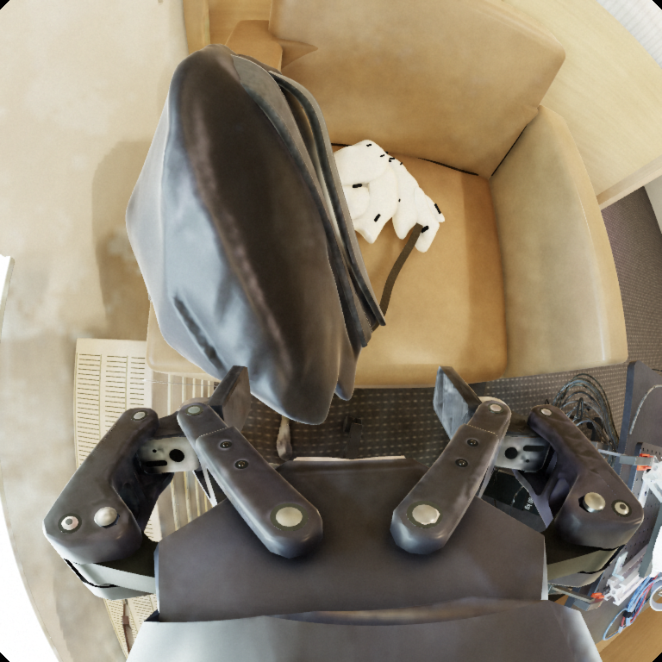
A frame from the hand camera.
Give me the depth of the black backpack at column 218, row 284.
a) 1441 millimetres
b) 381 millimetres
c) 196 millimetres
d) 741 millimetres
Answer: c) 196 millimetres
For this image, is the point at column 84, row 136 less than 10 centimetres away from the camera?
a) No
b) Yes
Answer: a) No
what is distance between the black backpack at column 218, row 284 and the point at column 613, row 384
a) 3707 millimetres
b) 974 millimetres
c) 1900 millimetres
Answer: c) 1900 millimetres
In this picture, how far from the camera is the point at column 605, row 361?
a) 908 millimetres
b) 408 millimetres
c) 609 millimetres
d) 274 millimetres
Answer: b) 408 millimetres
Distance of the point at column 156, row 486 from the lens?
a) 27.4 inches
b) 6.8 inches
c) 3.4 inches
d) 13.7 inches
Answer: c) 3.4 inches
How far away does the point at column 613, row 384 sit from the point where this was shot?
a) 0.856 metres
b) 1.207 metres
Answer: b) 1.207 metres
